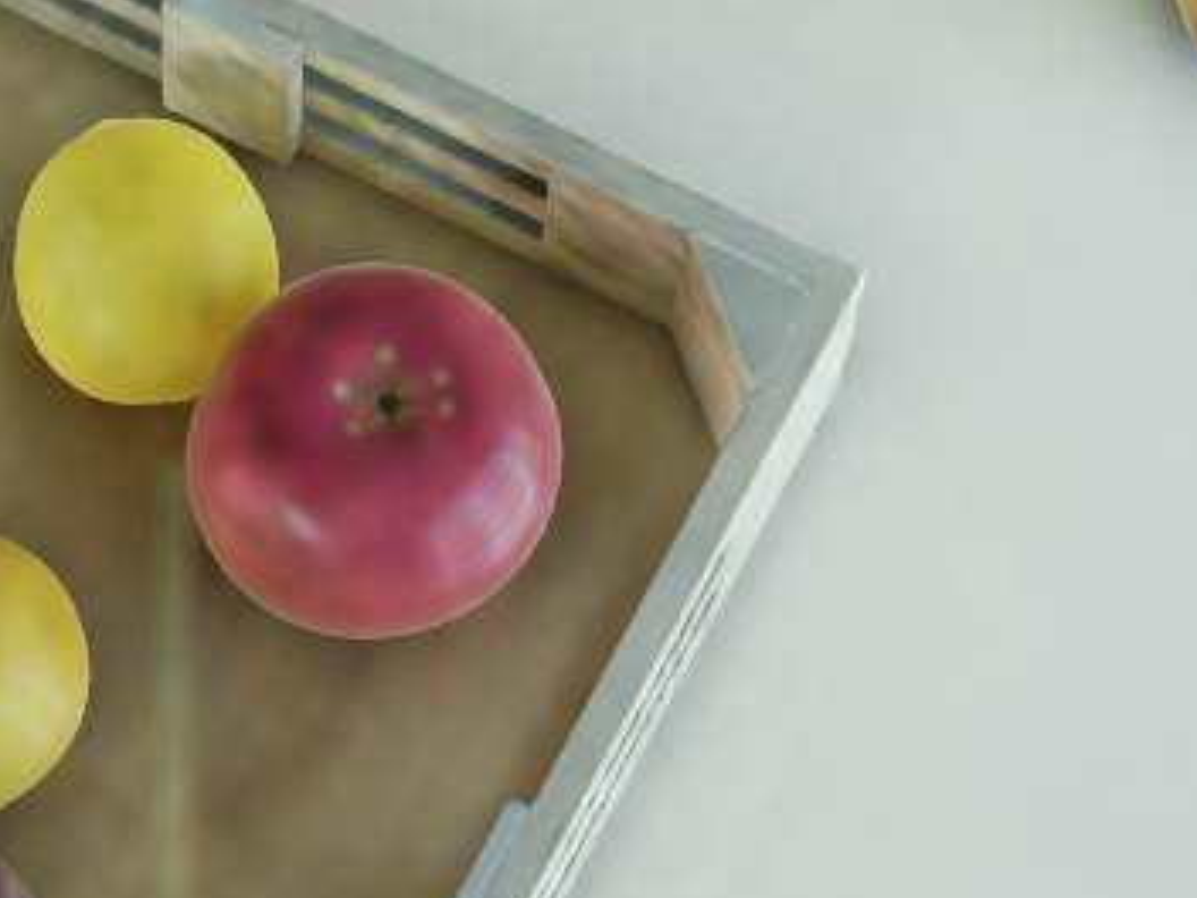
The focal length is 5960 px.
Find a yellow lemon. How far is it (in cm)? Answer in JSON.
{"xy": [124, 253], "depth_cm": 122.3}
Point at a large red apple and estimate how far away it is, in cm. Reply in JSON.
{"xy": [351, 440], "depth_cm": 118.7}
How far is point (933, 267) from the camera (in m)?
1.300
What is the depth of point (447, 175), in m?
1.271
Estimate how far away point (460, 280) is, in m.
1.282
